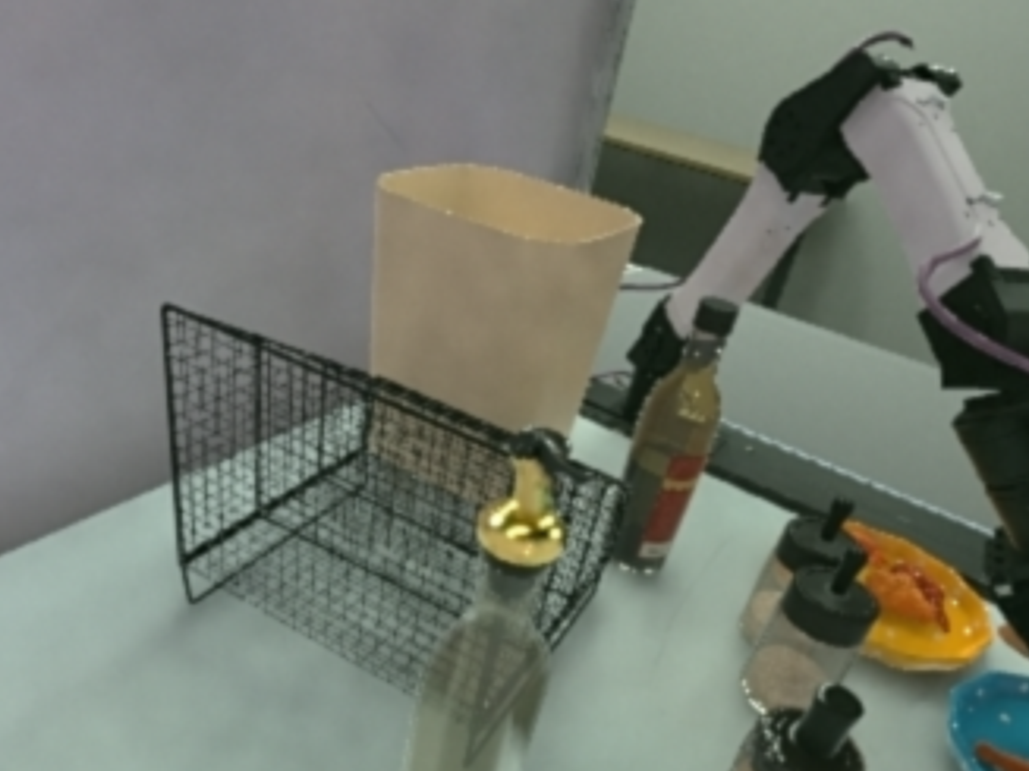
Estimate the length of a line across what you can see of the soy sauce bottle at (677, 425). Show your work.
True span ~ 22.1 cm
Edges: (624, 568), (712, 333)
Span in pixels = sqrt((712 - 624)**2 + (568 - 333)**2) = 251 px
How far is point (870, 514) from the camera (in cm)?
86.7
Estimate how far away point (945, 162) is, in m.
0.569
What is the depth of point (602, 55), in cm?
111.0
